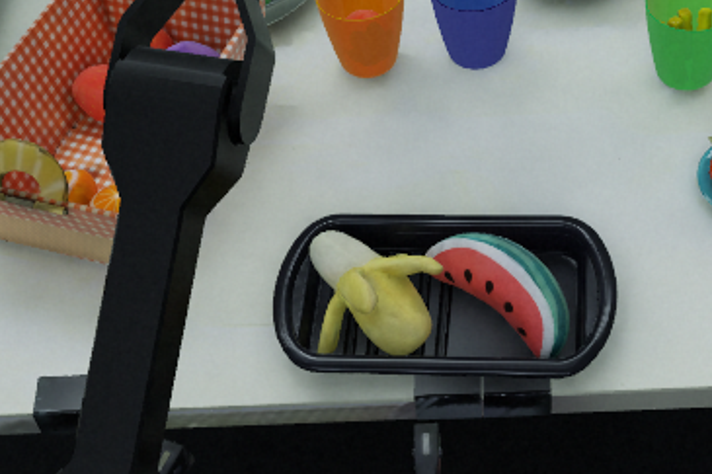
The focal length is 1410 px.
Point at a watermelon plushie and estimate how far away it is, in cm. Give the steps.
Location: (529, 283)
Edges: (448, 238), (569, 333)
Size in pixels = sqrt((569 - 448)^2 + (333 - 238)^2) = 154 px
Actual size ≈ 12.2 cm
Depth = focal length * actual size / size in pixels = 1410 * 12.2 / 154 = 111.7 cm
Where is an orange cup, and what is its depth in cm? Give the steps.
Location: (359, 53)
Edges: (326, 32), (403, 6)
Size in pixels = sqrt((403 - 326)^2 + (32 - 6)^2) = 81 px
Actual size ≈ 7.0 cm
Depth = focal length * actual size / size in pixels = 1410 * 7.0 / 81 = 121.9 cm
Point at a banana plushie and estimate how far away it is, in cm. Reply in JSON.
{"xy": [340, 256], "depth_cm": 105.1}
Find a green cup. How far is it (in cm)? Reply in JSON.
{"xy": [685, 57], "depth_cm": 116.3}
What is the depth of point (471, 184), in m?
1.166
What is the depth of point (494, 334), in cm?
106.6
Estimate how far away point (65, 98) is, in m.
1.228
